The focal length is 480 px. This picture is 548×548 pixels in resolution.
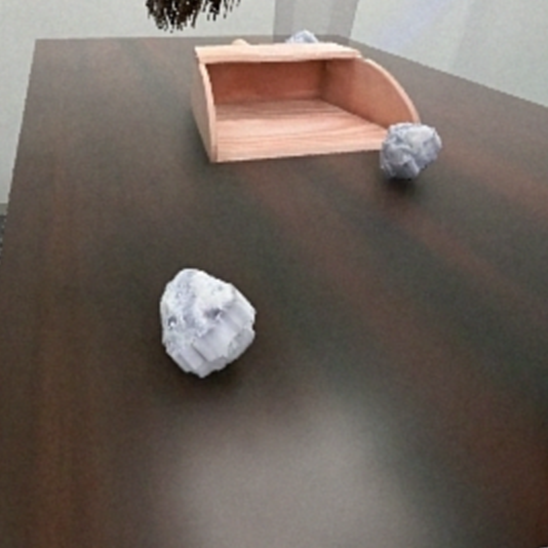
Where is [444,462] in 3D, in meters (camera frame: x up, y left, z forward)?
(-0.071, -0.062, 0.189)

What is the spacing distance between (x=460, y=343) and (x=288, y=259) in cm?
10.4

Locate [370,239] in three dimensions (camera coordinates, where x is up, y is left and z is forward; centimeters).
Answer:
(2.1, -5.9, 33.2)

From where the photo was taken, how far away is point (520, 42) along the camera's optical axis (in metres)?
1.79

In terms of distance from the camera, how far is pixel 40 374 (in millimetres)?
195

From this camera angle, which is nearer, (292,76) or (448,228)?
(448,228)

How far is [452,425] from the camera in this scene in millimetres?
205

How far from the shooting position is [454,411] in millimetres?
212

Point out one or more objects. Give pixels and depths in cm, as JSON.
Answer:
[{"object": "light wooden dustpan", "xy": [237, 111], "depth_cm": 53.5}]

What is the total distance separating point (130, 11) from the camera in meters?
1.57

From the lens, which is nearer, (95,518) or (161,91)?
(95,518)

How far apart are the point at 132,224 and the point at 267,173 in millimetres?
139

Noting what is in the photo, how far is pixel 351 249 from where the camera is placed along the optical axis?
12.51 inches

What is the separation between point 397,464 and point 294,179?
26.6cm

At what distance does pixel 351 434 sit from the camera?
7.63 inches

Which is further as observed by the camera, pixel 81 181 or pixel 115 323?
pixel 81 181

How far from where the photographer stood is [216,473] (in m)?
0.17

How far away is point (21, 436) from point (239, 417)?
0.281 feet
